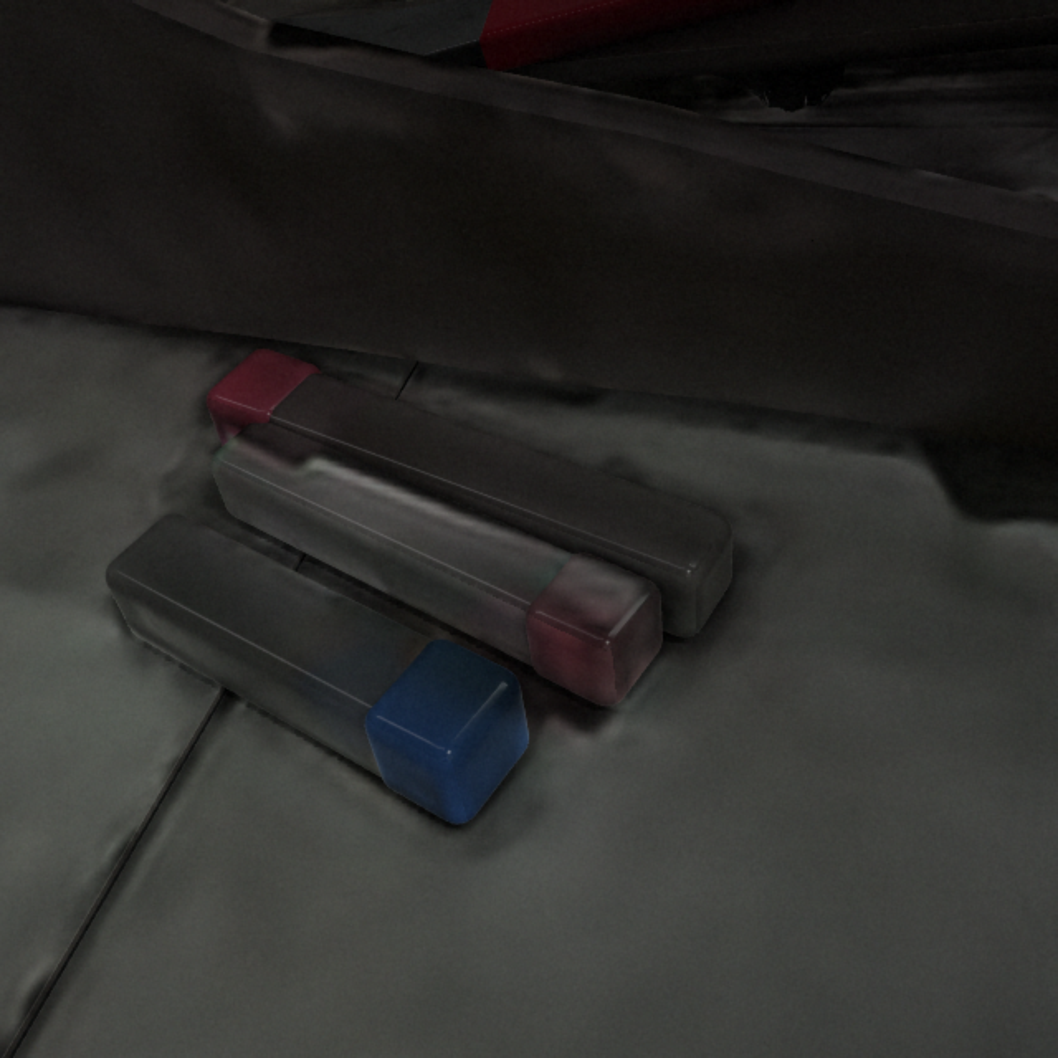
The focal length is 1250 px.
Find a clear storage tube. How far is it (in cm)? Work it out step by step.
Position in the image: (255, 605)
Endpoints: (281, 719), (351, 598)
Size in the image = √((351 - 281)² + (719 - 598)²) = 140 px
Actual size ≈ 2.0 cm
Depth = focal length × actual size / size in the image = 1250 × 2.0 / 140 = 17.9 cm
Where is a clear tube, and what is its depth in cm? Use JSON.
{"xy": [612, 627], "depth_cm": 16.2}
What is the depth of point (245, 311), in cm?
22.6
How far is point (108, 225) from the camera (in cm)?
21.7
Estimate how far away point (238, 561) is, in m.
0.175
